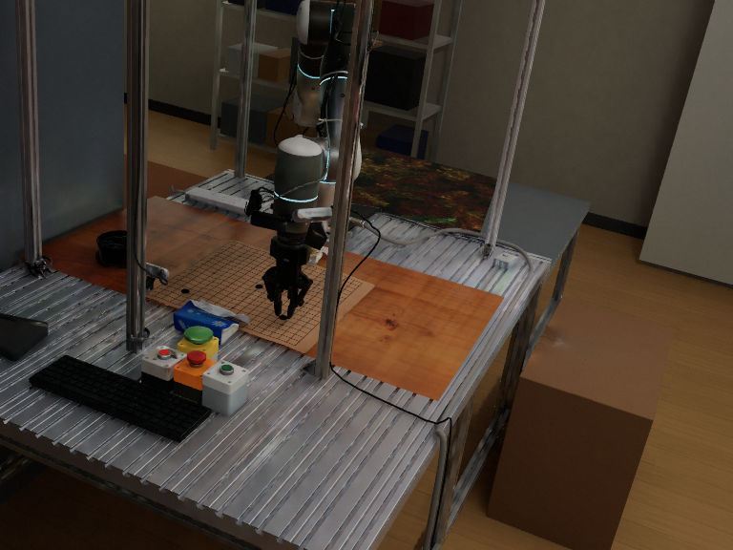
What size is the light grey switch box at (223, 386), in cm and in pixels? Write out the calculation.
Physical size ≈ 11.1 cm
Endpoints: (221, 414), (226, 360)
Size in the image = √((226 - 221)² + (414 - 360)²) = 54 px
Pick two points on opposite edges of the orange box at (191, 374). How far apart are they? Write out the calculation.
Physical size ≈ 10.3 cm
Endpoints: (183, 397), (200, 351)
Size in the image = √((200 - 183)² + (397 - 351)²) = 49 px
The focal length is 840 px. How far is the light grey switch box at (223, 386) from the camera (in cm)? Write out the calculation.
Depth = focal length · physical size / size in the image = 840 · 11.1 / 54 = 172.7 cm
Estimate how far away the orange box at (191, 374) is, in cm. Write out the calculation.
Depth = focal length · physical size / size in the image = 840 · 10.3 / 49 = 176.6 cm
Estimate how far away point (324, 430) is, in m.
1.709
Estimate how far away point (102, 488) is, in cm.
158.2
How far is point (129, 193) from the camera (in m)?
1.718
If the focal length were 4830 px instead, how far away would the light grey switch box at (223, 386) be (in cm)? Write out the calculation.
Depth = focal length · physical size / size in the image = 4830 · 11.1 / 54 = 992.8 cm
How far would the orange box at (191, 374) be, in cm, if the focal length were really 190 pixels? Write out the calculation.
Depth = focal length · physical size / size in the image = 190 · 10.3 / 49 = 39.9 cm
